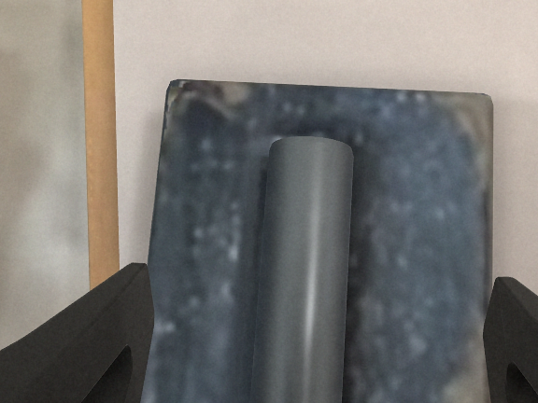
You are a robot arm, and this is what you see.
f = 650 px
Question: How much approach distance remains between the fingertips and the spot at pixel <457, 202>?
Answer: Approx. 2.7 in

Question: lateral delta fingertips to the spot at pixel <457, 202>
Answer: 1.5 in right

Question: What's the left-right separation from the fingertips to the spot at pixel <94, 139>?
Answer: 3.4 in left

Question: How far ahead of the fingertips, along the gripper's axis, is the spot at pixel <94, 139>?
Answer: Approx. 4.9 in

